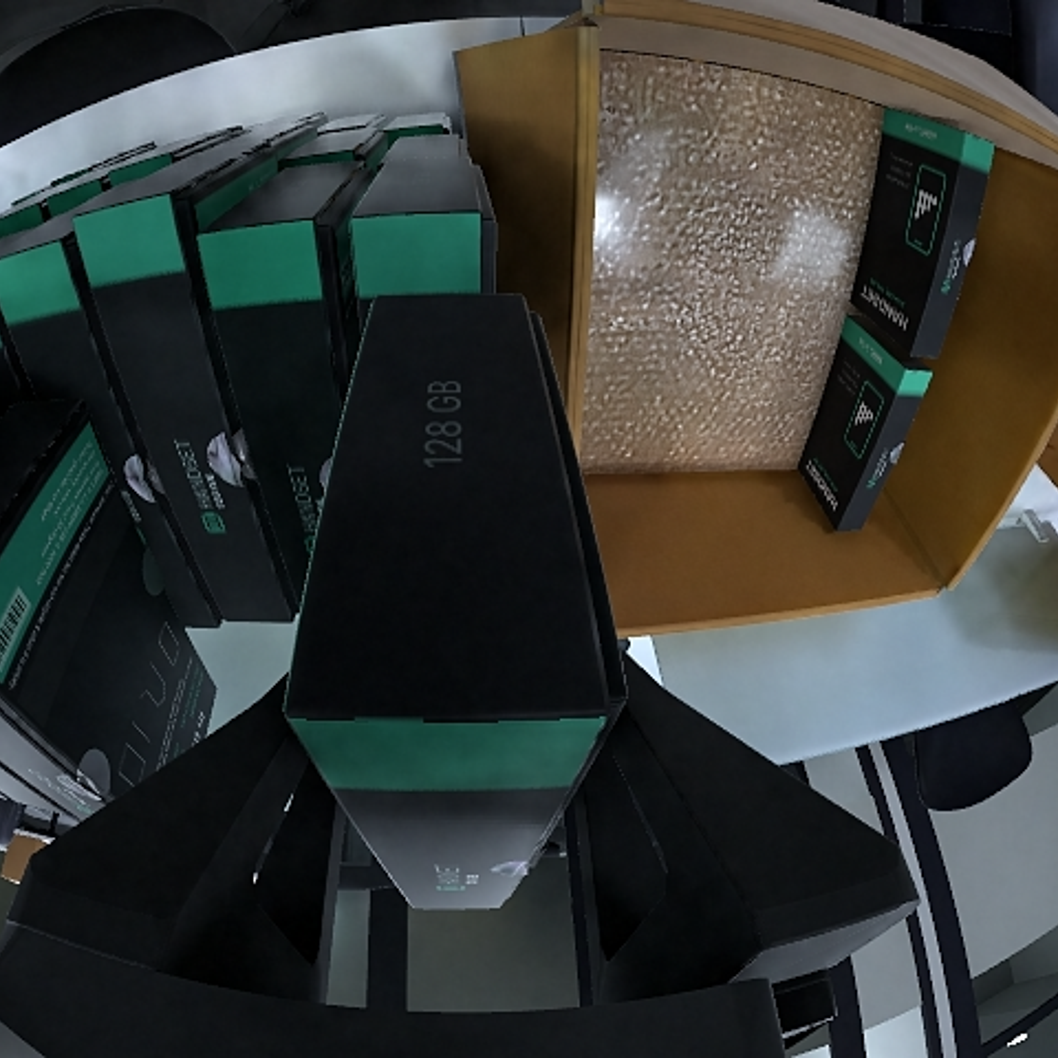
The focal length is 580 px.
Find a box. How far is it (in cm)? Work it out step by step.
Pixel: (450, 765)
Edges: (302, 600), (610, 600)
Size in the image = 610 - 302 = 308 px
Actual size ≈ 4.0 cm
Distance from the camera = focal length * actual size / size in the image = 580 * 4.0 / 308 = 7.5 cm
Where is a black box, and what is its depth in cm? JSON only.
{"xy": [909, 173], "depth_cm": 31.5}
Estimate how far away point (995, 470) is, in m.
0.393
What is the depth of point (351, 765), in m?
0.071
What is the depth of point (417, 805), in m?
0.085
